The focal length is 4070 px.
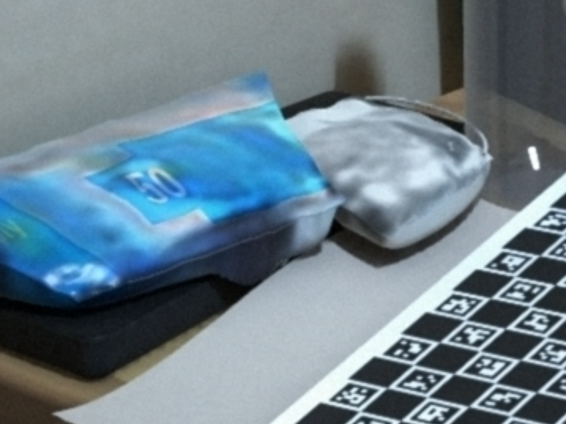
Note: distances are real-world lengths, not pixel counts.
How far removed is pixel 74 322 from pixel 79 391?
0.033 metres

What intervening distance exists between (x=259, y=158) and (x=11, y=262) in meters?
0.140

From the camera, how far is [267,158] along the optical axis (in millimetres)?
1827

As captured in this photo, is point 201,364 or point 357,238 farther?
point 357,238

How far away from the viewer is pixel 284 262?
181.4 cm

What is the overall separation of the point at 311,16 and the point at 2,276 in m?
0.325

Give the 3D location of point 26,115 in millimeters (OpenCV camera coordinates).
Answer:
(-120, -45, 1893)

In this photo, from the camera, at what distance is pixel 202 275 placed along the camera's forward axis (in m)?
1.778

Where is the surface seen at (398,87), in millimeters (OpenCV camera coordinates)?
(59, -64, 2078)

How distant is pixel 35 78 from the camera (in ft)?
6.204

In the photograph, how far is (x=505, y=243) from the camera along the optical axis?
1.768 m

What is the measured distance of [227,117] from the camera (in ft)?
6.140

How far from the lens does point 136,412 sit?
66.32 inches

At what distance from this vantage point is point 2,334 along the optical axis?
5.783ft

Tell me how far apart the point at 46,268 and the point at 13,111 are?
0.527ft
